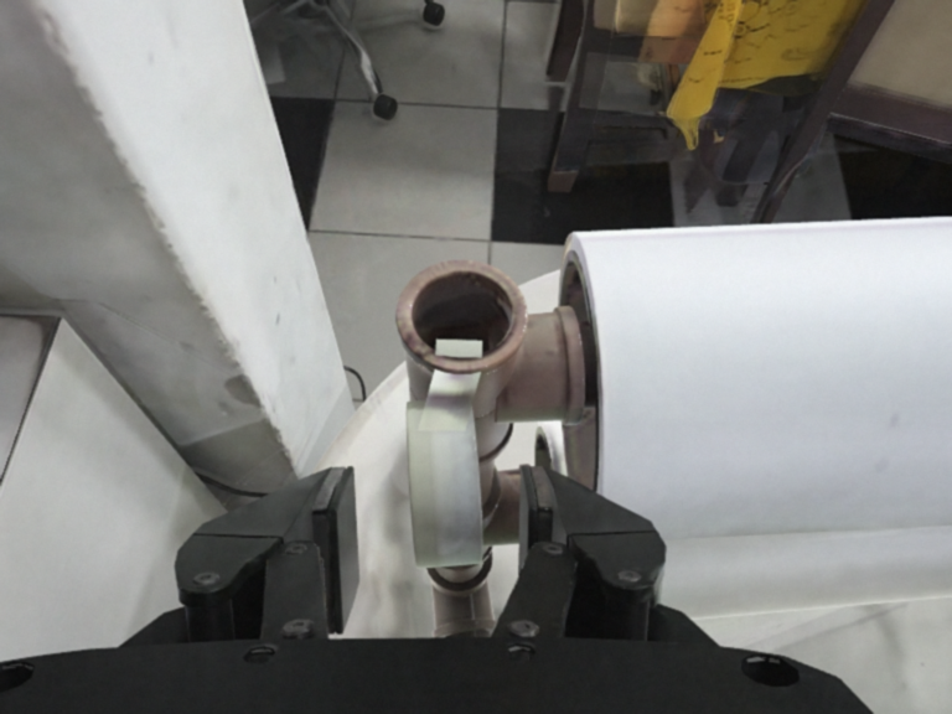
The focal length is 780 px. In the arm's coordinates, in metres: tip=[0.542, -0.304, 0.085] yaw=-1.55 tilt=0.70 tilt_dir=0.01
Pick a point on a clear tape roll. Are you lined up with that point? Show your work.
Clear tape roll: pixel (441, 512)
Going straight down, the gripper lands at: (441, 543)
Offset right in the picture ≈ 0.000 m
Offset up in the picture ≈ 0.006 m
Picture right, in the arm's axes = (cos(yaw), sin(yaw)) = (cos(-1.55), sin(-1.55)) = (0.021, -1.000)
Picture up, in the arm's axes = (-sin(yaw), cos(yaw)) = (1.000, 0.021)
Move = offset right × picture right + offset up × picture up = 0.000 × (0.021, -1.000) + 0.006 × (1.000, 0.021) = (0.006, 0.000) m
Goal = tip + move = (0.542, -0.304) + (0.006, 0.000) = (0.548, -0.304) m
Length of the move = √(0.006² + 0.000²) = 0.006 m
Lined up (within 0.02 m)? 0.006 < 0.02, so yes
